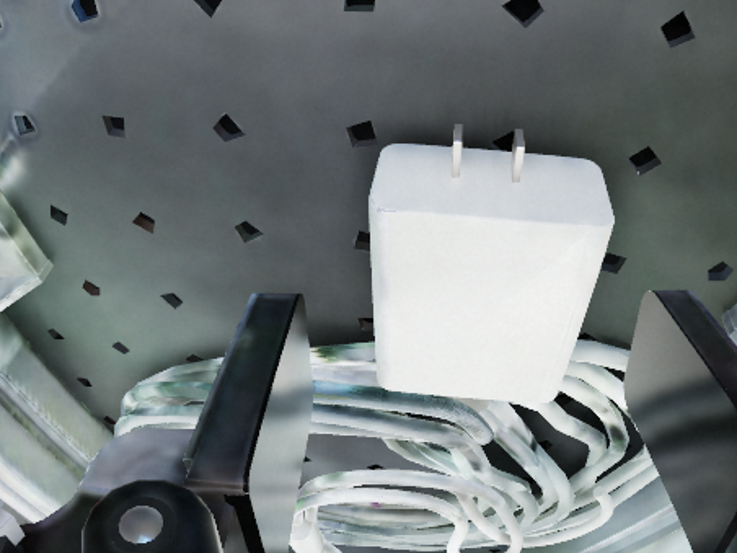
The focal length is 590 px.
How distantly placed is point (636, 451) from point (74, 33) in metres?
0.183

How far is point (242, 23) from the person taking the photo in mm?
89

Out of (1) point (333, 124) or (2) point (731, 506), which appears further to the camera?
(1) point (333, 124)

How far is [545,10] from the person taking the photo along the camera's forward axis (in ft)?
0.260

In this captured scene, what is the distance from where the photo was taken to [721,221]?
0.100m

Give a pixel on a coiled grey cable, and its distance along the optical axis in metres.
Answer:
(480, 491), 0.134 metres

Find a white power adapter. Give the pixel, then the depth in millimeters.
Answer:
[524, 232], 85 millimeters

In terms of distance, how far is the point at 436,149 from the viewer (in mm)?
98

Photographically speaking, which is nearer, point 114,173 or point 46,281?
point 114,173

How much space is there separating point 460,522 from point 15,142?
140mm

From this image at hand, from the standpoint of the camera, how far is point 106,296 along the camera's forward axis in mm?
147

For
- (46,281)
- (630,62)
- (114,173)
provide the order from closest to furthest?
(630,62) < (114,173) < (46,281)

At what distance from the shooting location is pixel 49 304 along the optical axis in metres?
0.156

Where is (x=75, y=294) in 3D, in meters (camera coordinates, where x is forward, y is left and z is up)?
(0.150, 0.081, -0.006)

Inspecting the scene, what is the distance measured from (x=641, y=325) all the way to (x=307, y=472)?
0.147 m

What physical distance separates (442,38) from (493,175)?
2.3 cm

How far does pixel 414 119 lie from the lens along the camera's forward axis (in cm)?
9.7

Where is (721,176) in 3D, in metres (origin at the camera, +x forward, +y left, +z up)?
(0.093, -0.065, 0.018)

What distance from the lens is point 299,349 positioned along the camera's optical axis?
8.1 cm
